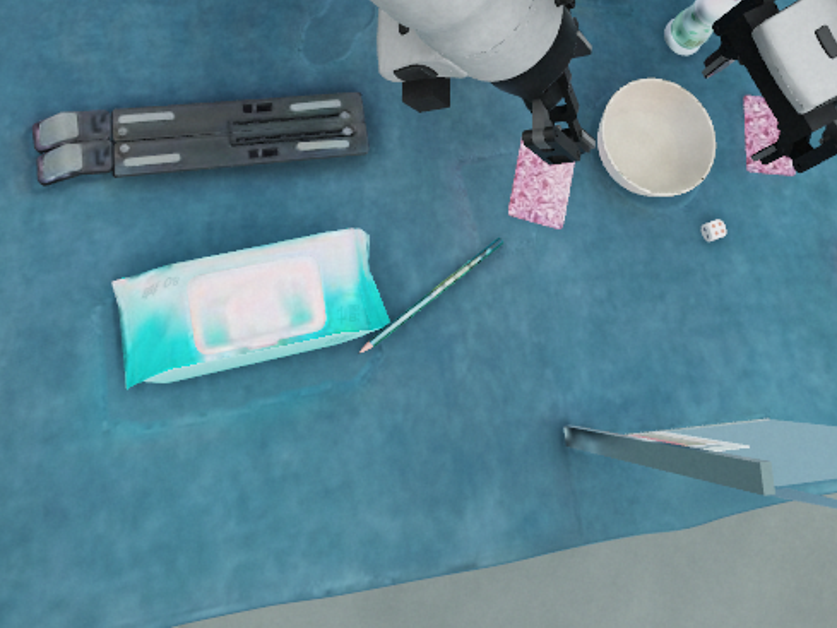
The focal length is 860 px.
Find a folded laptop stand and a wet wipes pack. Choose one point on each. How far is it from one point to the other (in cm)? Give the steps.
Folded laptop stand: pixel (67, 134), depth ≈ 72.9 cm
Wet wipes pack: pixel (172, 303), depth ≈ 68.6 cm
Gap in the image plane ≈ 17.2 cm
Depth gap = 72.9 - 68.6 = 4.3 cm
Distance = √(gap in the image plane² + depth gap²) = √(17.2² + 4.3²) = 17.7 cm
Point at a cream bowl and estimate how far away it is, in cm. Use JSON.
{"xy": [671, 158], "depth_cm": 86.0}
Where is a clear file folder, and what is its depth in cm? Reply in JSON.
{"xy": [815, 452], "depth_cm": 60.1}
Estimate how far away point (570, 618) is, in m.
1.45
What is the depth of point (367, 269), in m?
0.75
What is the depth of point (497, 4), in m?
0.50
